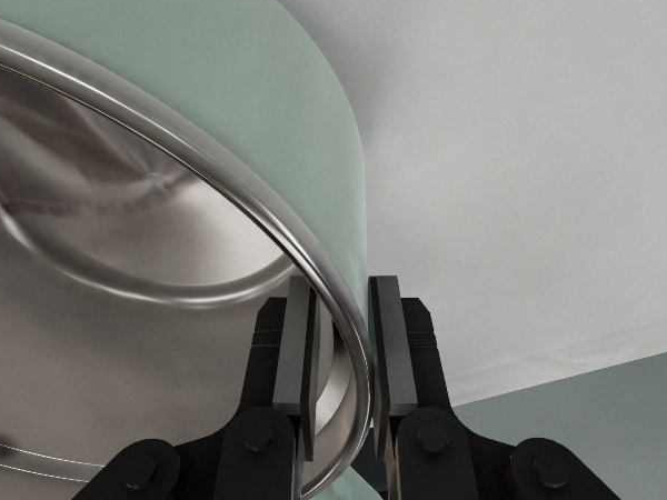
Query: Which is at less depth: the point at column 597, row 281 or the point at column 509, row 469?
Result: the point at column 509, row 469
Query: Checking: how far is the point at column 88, row 399 from my camera right now in cm?
Result: approximately 17.6 centimeters
Query: Give me the range from the camera to the point at column 415, row 488. (in cm)
Result: approximately 7.4 centimeters
Query: Work out how far the point at column 392, row 379 is from the camera's viewpoint. (in cm)
Result: approximately 9.1 centimeters
Query: What distance is the point at column 344, row 283 from the camera at in cm?
Result: approximately 8.2 centimeters
Query: What is the distance between the camera and the point at column 361, row 329 in cm?
Result: approximately 8.6 centimeters
